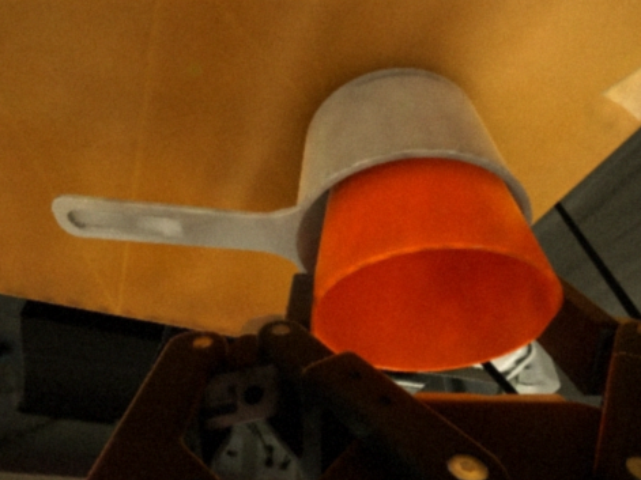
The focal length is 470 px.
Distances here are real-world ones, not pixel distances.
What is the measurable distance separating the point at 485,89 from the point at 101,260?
22.6cm

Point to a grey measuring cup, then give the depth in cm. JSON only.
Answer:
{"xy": [366, 138], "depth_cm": 15.3}

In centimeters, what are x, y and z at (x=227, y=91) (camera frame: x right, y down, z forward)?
(-3.8, -6.1, 19.2)

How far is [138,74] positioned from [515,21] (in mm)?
144

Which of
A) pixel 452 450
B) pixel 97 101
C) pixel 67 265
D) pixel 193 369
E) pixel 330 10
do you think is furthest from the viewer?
pixel 67 265

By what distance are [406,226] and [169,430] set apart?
0.08 m

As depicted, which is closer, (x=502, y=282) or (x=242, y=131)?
(x=502, y=282)

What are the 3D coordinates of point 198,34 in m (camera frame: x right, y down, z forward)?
(-0.046, -0.076, 0.173)

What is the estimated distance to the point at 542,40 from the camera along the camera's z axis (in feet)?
0.58

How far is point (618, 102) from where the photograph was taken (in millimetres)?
198

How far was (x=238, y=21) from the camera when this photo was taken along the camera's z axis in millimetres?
170

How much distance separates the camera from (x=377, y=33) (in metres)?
0.17

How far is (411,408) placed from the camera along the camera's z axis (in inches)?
3.18

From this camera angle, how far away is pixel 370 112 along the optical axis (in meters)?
0.16

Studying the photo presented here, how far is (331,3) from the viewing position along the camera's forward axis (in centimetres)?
16.6

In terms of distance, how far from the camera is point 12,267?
279 mm
